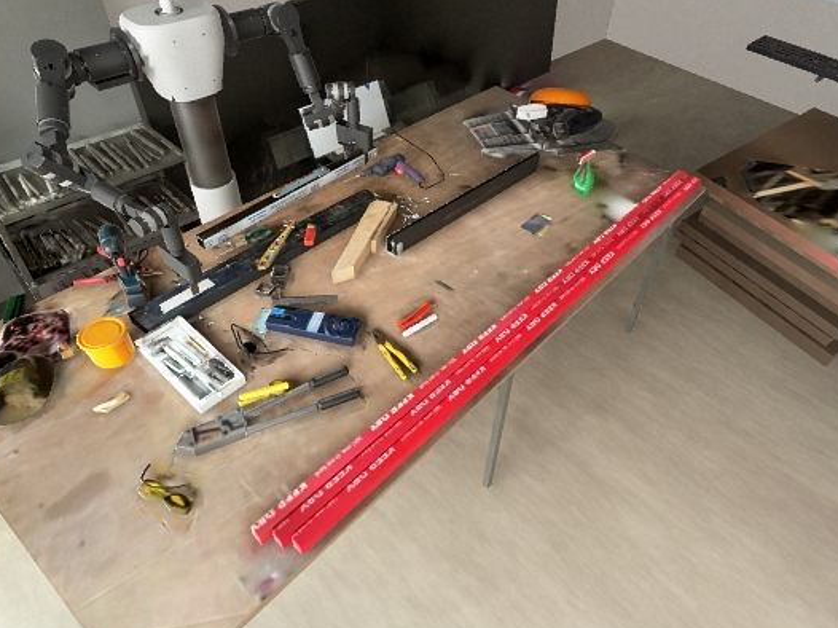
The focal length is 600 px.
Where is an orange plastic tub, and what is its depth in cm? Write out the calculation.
Position in the image: (104, 335)
Endpoints: (94, 319), (117, 366)
Apparent size = √((117 - 94)² + (366 - 319)²) = 52 px
Actual size ≈ 15.1 cm
Depth = focal length × actual size / apparent size = 600 × 15.1 / 52 = 174.2 cm
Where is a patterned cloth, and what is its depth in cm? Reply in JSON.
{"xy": [35, 338], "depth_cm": 173.3}
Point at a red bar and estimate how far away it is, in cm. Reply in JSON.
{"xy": [400, 450], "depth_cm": 154.9}
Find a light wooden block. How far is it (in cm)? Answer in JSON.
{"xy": [378, 215], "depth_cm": 222.3}
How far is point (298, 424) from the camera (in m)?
1.628
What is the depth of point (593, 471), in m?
2.569
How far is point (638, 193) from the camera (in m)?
2.551
